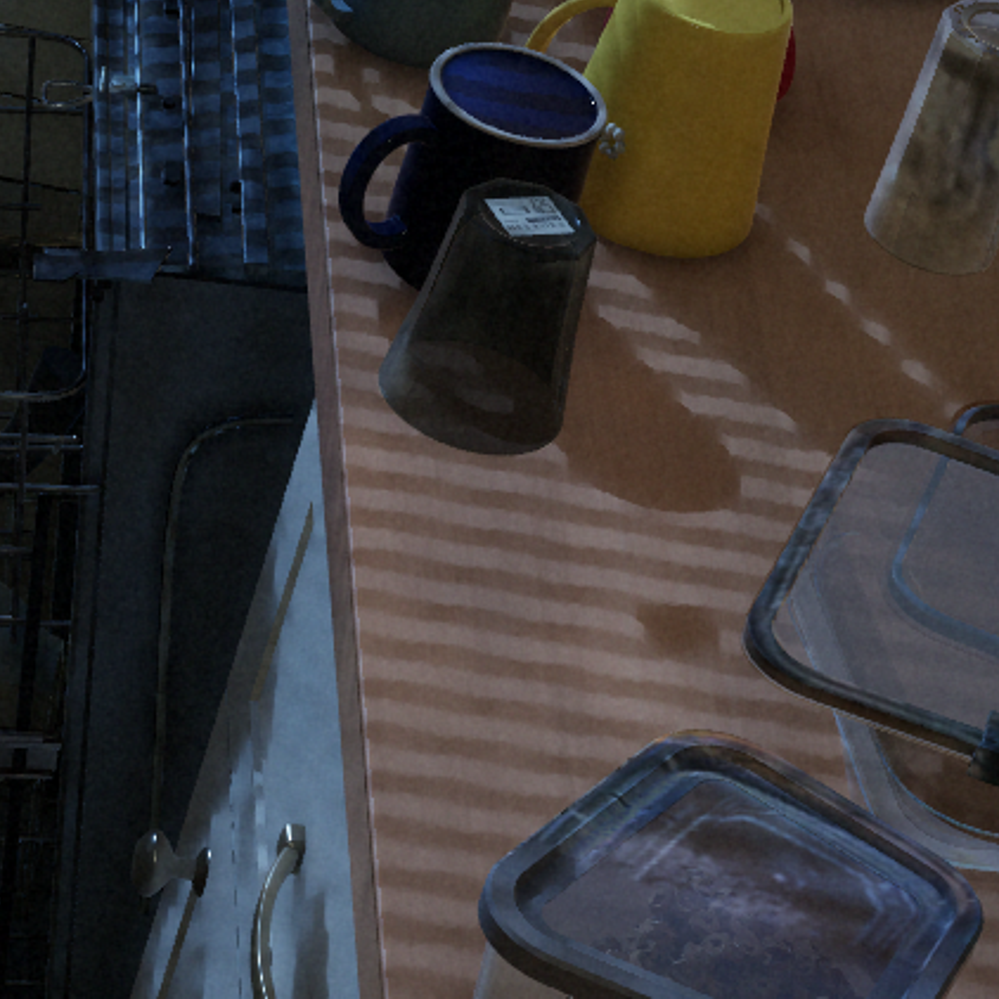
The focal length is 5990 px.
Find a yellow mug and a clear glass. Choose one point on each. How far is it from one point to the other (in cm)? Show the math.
Yellow mug: pixel (664, 178), depth ≈ 280.6 cm
Clear glass: pixel (505, 389), depth ≈ 263.0 cm
Difference in the image plane ≈ 11.8 cm
Depth difference = 280.6 - 263.0 = 17.6 cm
Total distance = √(difference in the image plane² + depth difference²) = √(11.8² + 17.6²) = 21.2 cm
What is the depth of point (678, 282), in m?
2.808
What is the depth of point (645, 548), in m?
2.618
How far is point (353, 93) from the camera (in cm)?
287.5
